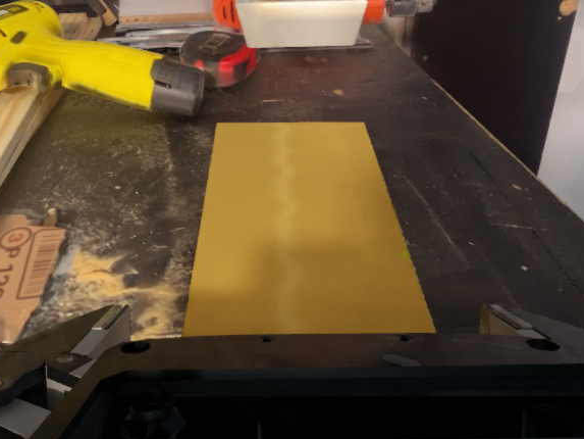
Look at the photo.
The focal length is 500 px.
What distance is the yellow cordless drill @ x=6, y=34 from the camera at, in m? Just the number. 0.356
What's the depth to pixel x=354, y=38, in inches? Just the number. 12.2
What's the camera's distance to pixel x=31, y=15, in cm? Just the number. 37.9
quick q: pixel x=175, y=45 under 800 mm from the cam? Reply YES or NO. YES
